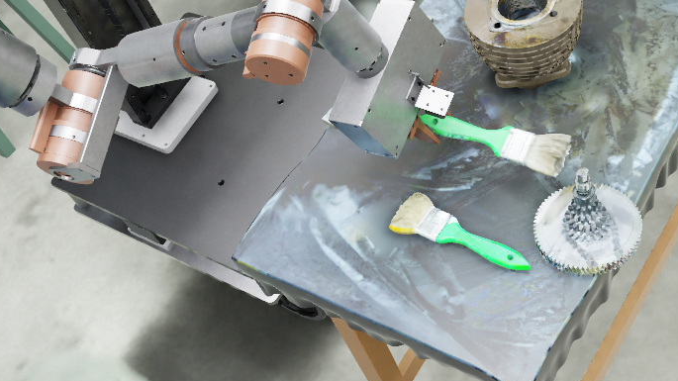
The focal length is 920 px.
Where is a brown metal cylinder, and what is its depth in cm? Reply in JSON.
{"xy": [528, 48], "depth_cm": 102.8}
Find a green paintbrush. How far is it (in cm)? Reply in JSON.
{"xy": [526, 153], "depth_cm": 98.9}
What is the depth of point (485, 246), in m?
1.017
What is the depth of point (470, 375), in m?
1.000
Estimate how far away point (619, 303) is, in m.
1.687
